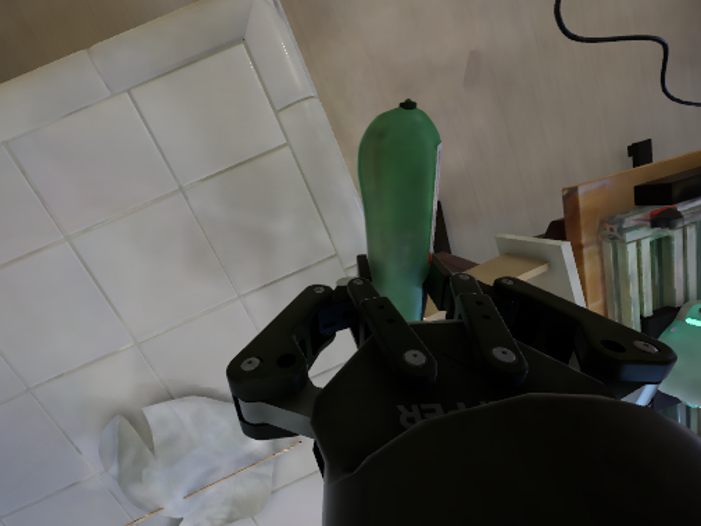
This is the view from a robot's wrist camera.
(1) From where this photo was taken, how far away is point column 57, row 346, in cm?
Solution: About 25.3 cm
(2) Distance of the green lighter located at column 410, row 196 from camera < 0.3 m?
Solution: Yes
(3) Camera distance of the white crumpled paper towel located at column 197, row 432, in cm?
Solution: About 26.1 cm
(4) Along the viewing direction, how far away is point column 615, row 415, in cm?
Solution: About 3.7 cm
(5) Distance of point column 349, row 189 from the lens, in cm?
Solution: About 24.8 cm
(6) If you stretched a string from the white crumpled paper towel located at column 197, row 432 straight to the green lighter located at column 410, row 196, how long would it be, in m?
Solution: About 0.298 m
